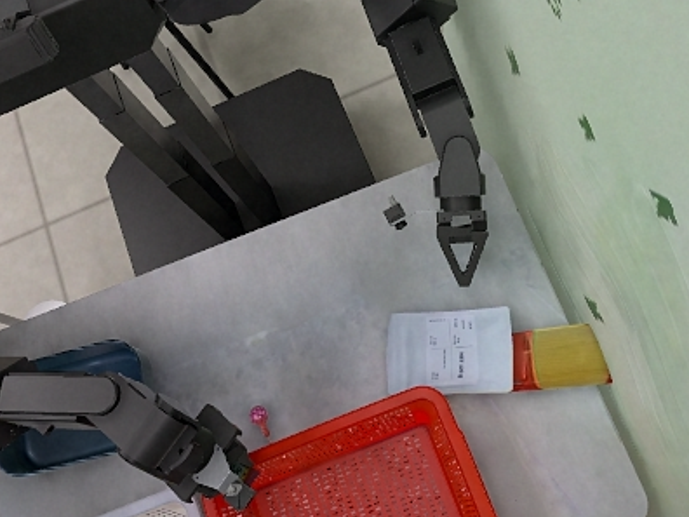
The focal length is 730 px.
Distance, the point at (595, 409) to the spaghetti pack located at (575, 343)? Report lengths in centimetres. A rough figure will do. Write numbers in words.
ten centimetres

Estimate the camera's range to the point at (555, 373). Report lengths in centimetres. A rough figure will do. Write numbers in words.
one hundred two centimetres

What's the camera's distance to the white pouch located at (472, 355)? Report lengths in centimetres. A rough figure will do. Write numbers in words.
one hundred four centimetres

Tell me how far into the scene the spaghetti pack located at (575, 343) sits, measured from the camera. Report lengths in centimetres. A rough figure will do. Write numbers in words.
one hundred three centimetres

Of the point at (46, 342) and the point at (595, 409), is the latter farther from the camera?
no

